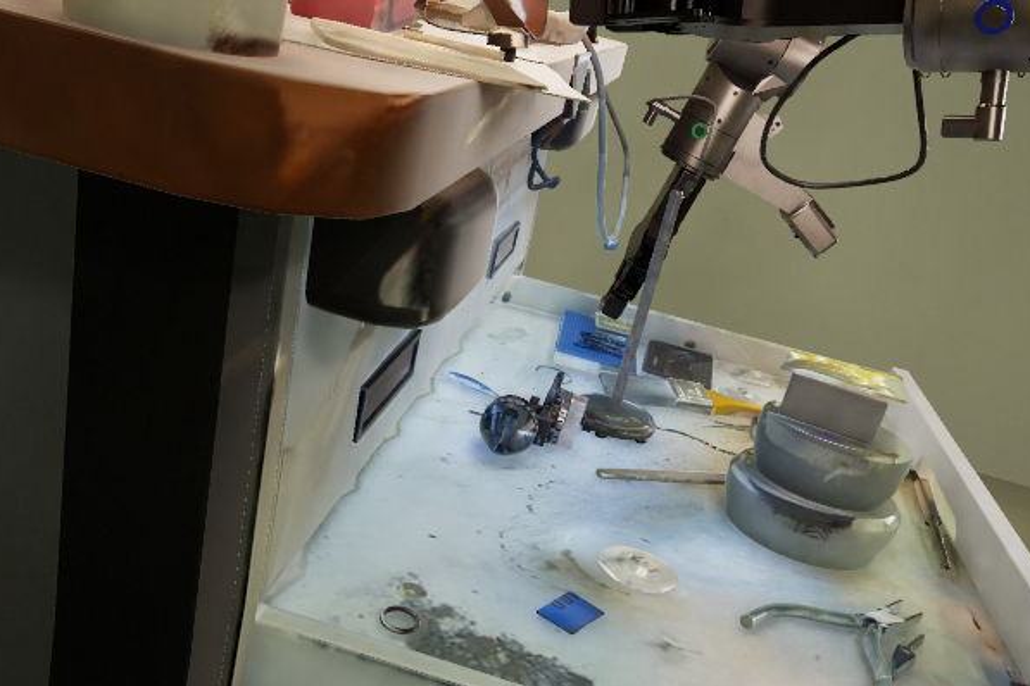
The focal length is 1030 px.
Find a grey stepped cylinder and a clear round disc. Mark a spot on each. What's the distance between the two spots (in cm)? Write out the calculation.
Grey stepped cylinder: pixel (861, 462), depth ≈ 65.8 cm
Clear round disc: pixel (649, 579), depth ≈ 61.7 cm
Offset in the image plane ≈ 15.8 cm
Depth offset = 65.8 - 61.7 = 4.1 cm
Total distance = √(offset in the image plane² + depth offset²) = √(15.8² + 4.1²) = 16.3 cm
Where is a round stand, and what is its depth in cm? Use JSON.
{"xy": [620, 412], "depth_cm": 84.0}
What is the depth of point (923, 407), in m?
0.938
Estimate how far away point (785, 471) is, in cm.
68.2
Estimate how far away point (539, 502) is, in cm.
68.9
